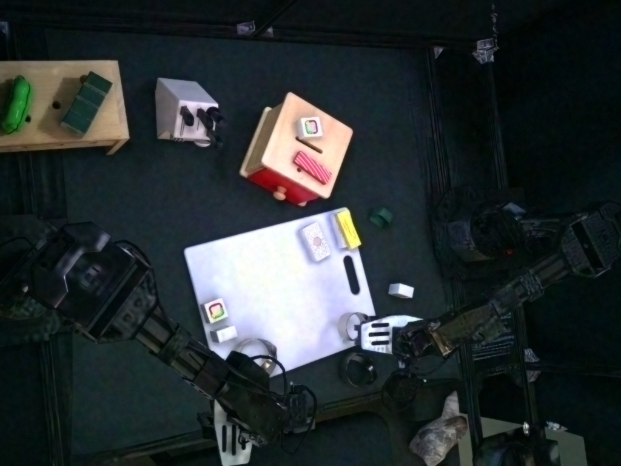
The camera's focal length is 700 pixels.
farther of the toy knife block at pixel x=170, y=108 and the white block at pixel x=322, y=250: The white block.
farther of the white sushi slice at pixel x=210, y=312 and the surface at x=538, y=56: The surface at x=538, y=56.
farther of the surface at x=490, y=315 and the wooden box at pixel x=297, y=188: The wooden box at pixel x=297, y=188.
